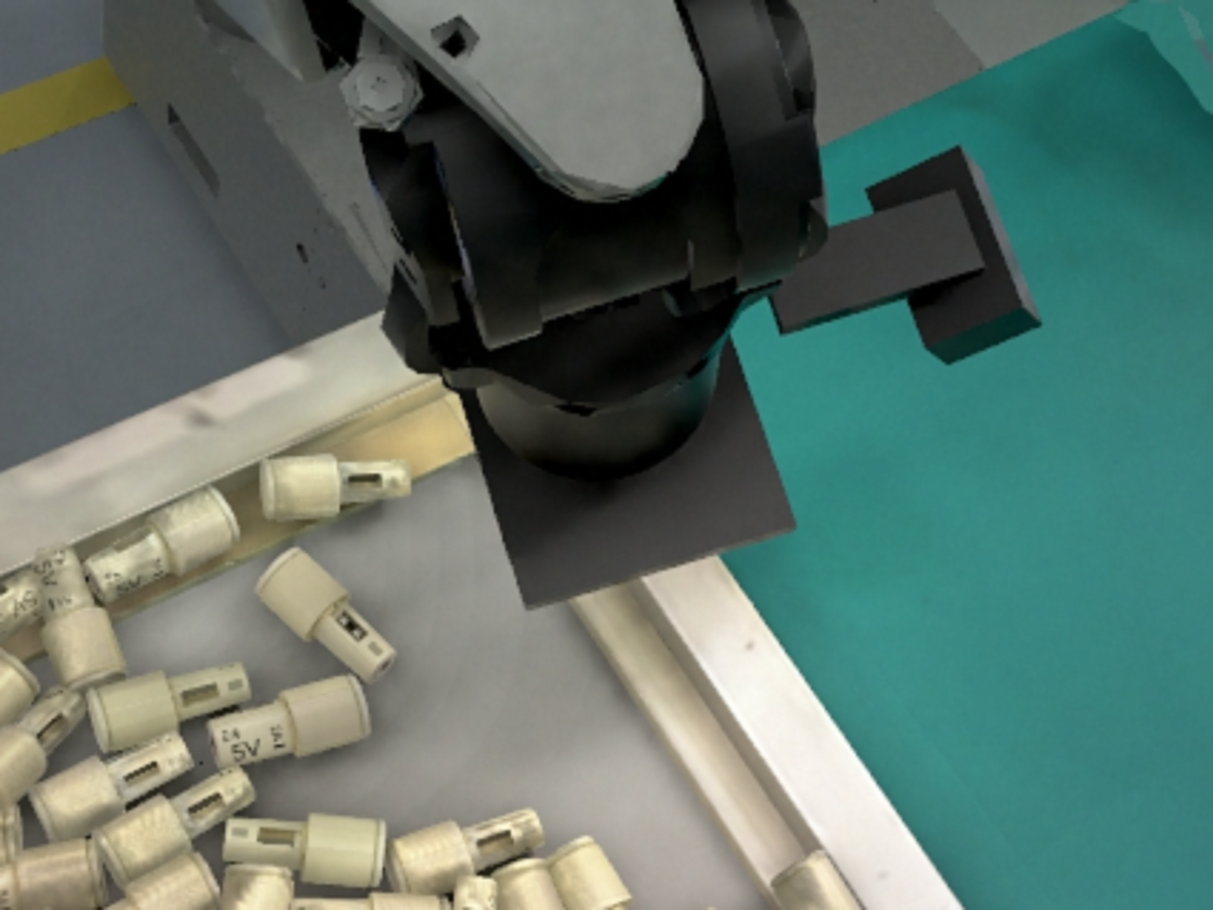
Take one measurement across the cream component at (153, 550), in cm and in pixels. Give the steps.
Actual size ≈ 4.7 cm
Edges: (91, 585), (231, 509)
Size in the image = √((231 − 91)² + (585 − 509)²) = 159 px
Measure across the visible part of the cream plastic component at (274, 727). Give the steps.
Actual size ≈ 4.6 cm
Edges: (211, 743), (366, 704)
Size in the image = √((366 − 211)² + (743 − 704)²) = 160 px
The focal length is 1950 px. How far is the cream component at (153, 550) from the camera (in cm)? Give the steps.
Distance = focal length × actual size ÷ size in the image = 1950 × 4.7 ÷ 159 = 57.6 cm
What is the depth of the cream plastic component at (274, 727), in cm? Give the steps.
Distance = focal length × actual size ÷ size in the image = 1950 × 4.6 ÷ 160 = 56.1 cm
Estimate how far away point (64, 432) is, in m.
1.426
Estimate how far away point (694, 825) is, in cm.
58.3
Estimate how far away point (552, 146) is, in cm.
29.7
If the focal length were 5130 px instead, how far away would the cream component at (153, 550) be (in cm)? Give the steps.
Distance = focal length × actual size ÷ size in the image = 5130 × 4.7 ÷ 159 = 151.6 cm
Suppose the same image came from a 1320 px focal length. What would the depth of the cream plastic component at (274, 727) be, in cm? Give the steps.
Distance = focal length × actual size ÷ size in the image = 1320 × 4.6 ÷ 160 = 37.9 cm
